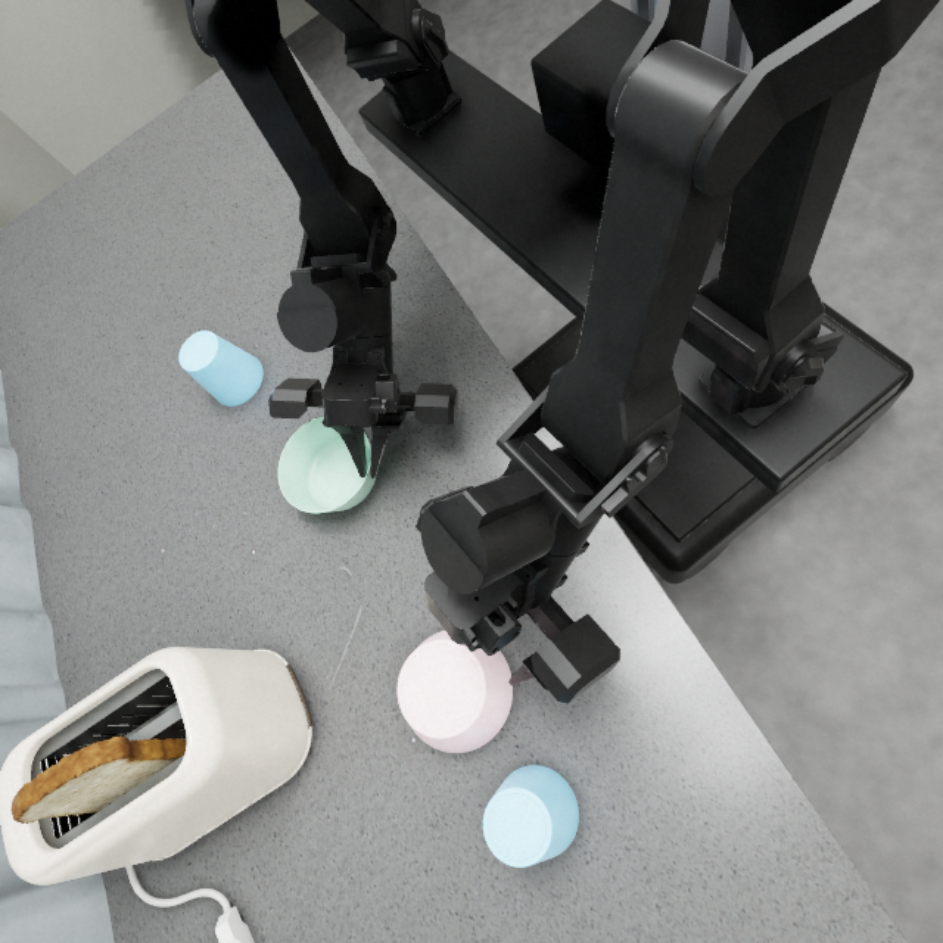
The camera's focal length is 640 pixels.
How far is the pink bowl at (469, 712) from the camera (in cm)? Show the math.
Physical size ≈ 10.9 cm
Edges: (399, 674), (508, 715)
Size in the image = √((508 − 399)² + (715 − 674)²) = 116 px
Depth = focal length × physical size ÷ size in the image = 640 × 10.9 ÷ 116 = 60.1 cm
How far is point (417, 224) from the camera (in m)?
1.91
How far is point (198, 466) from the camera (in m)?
0.81
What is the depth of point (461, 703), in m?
0.57
